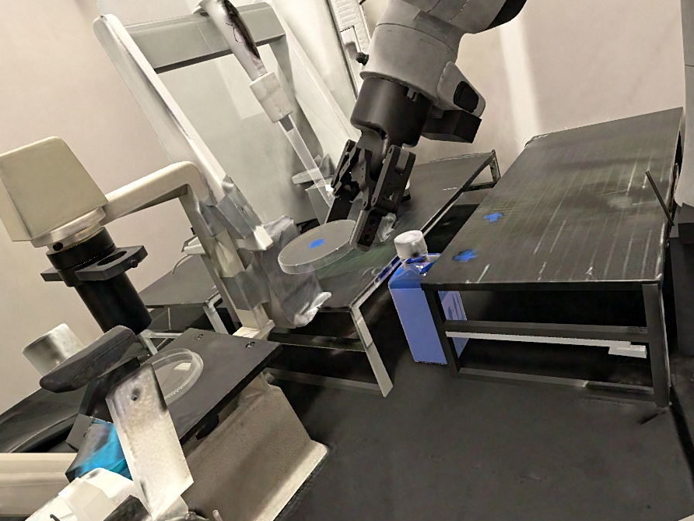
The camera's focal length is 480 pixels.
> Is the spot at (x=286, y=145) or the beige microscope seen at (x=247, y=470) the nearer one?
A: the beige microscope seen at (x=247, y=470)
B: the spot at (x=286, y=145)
A
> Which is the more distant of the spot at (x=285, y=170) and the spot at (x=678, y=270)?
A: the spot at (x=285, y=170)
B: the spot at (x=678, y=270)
A
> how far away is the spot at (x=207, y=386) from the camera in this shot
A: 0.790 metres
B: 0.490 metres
B
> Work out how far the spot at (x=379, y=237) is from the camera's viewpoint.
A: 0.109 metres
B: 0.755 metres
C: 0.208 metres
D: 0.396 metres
B
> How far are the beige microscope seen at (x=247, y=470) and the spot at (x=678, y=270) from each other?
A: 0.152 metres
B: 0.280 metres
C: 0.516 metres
C
